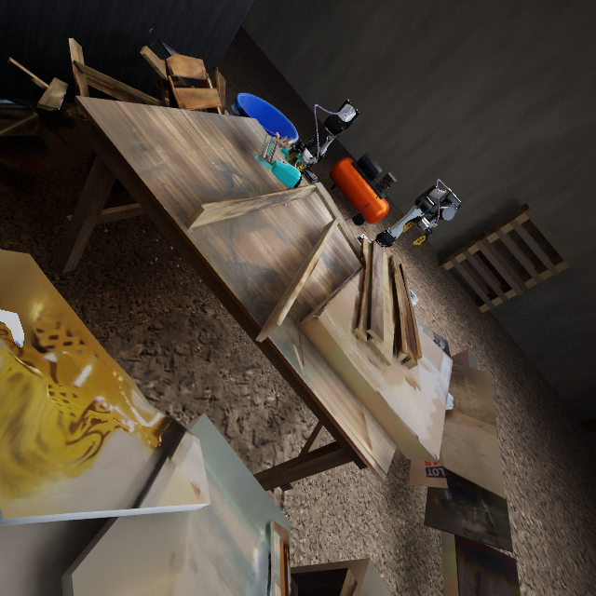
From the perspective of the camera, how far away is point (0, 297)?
0.949 metres

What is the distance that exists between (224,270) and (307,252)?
50.7 cm

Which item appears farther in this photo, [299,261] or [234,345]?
[234,345]

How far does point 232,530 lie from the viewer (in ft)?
3.103

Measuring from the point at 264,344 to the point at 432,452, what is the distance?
2.177 feet

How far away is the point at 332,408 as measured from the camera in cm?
110.8

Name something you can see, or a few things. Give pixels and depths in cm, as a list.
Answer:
- long narrow wooden plank [220,211]: 116.6 cm
- wooden strip [411,364]: 131.8 cm
- long wood strip [319,247]: 140.6 cm
- teal nail gun [291,181]: 151.4 cm
- cardboard box [418,424]: 119.5 cm

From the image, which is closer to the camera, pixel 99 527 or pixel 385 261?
pixel 99 527

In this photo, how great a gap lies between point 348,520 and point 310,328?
1234 mm

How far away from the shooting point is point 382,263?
1.663 meters

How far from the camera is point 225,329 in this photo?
6.562 ft

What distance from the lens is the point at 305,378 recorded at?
110.1 centimetres

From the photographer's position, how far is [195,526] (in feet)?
2.931

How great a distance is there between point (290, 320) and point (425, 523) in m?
1.422

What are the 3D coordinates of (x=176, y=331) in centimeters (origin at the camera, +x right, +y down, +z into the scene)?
(-62.8, 17.1, 179.3)

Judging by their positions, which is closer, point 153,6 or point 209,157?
point 209,157

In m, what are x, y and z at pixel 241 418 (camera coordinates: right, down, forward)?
(-0.283, 0.606, 1.745)

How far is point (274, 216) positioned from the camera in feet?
4.962
